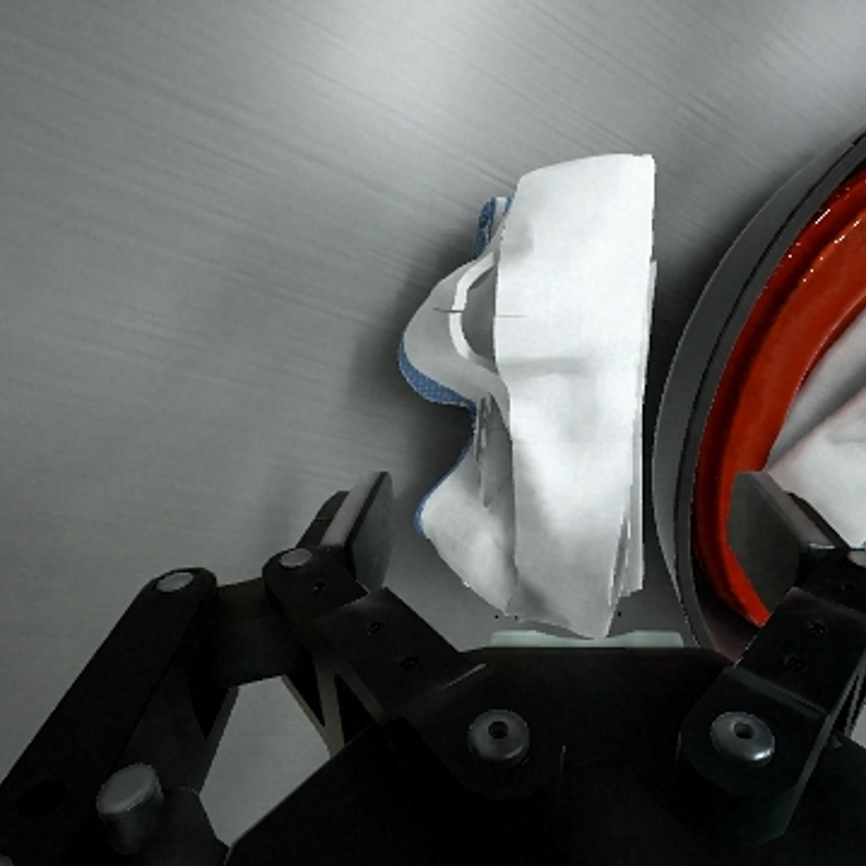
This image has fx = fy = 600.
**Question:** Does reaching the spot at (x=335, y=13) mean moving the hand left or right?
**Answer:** left

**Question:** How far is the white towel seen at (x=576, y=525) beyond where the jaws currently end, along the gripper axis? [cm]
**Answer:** 1

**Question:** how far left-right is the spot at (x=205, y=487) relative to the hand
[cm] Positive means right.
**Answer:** -12

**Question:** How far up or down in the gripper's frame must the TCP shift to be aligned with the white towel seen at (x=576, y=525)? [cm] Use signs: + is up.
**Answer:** -2

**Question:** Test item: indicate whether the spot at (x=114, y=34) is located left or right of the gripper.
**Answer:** left

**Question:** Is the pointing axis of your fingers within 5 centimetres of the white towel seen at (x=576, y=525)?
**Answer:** Yes

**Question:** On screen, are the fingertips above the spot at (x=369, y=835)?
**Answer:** Yes

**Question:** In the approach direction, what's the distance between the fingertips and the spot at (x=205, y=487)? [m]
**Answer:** 0.04

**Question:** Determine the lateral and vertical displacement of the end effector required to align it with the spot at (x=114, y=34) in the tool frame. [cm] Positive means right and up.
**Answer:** (-12, 11)

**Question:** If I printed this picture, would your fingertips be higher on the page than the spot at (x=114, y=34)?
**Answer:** No

